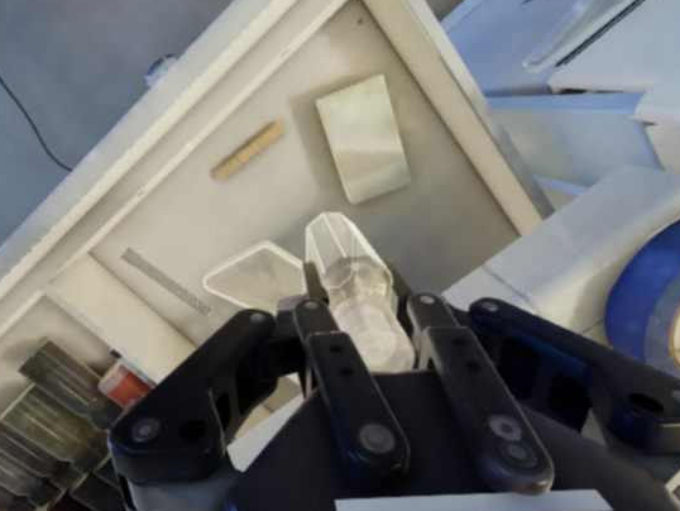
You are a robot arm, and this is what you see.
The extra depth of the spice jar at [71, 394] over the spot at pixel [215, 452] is 29 centimeters.
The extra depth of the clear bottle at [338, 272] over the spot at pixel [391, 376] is 4 centimeters.
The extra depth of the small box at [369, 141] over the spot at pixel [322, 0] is 8 centimeters.
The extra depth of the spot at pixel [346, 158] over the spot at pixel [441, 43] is 6 centimeters.
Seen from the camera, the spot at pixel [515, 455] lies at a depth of 7 centimeters.
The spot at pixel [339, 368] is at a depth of 9 centimeters.
